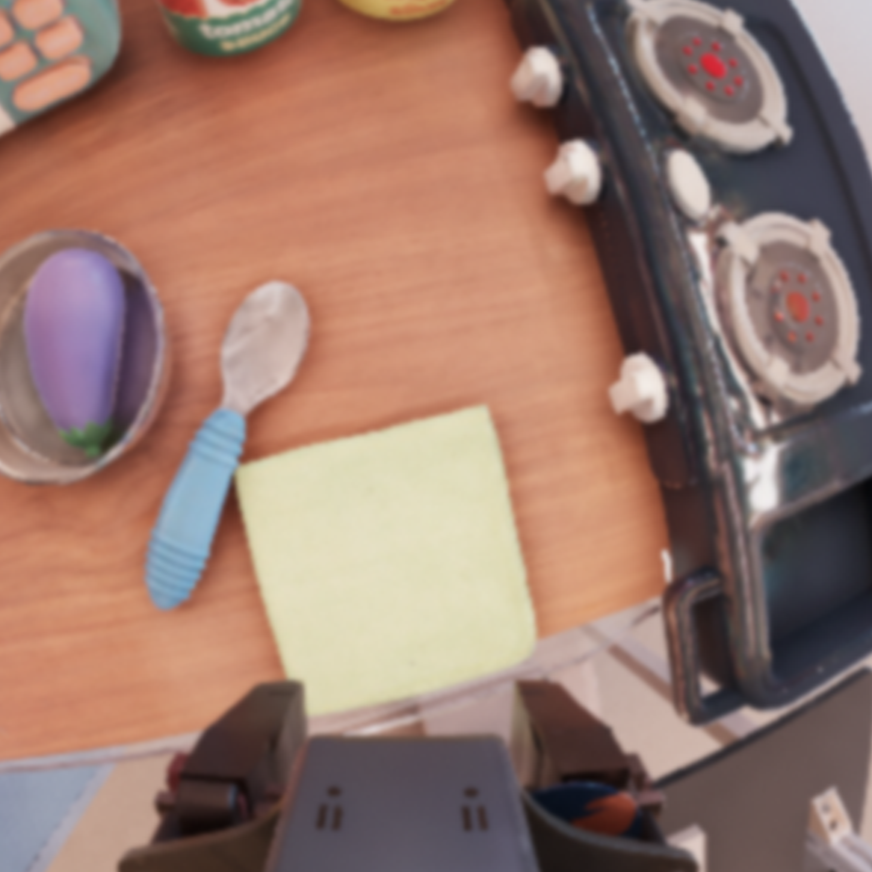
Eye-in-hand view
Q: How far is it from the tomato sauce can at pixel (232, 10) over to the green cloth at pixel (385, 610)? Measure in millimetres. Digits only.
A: 253
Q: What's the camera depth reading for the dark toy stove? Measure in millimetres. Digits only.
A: 240
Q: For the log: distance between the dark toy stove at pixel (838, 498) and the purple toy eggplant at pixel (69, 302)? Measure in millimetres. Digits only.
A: 346
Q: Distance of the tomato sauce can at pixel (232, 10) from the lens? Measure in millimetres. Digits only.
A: 178
